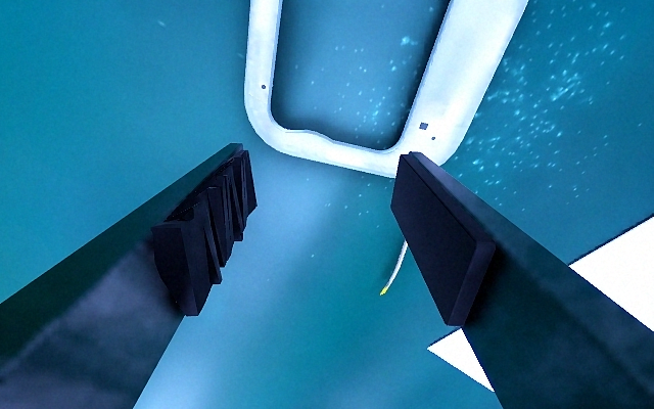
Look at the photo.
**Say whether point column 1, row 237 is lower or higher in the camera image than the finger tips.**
In the camera image, point column 1, row 237 appears lower than the finger tips.

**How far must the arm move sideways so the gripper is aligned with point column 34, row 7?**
From here, 108 mm left.

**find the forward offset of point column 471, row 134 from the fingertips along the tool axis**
About 40 mm.

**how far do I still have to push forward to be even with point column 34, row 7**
43 mm.

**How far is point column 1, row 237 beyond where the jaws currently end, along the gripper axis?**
About 47 mm, forward only.

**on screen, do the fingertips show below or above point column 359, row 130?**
The fingertips appear below point column 359, row 130 in the photo.

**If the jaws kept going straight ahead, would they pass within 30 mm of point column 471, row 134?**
no

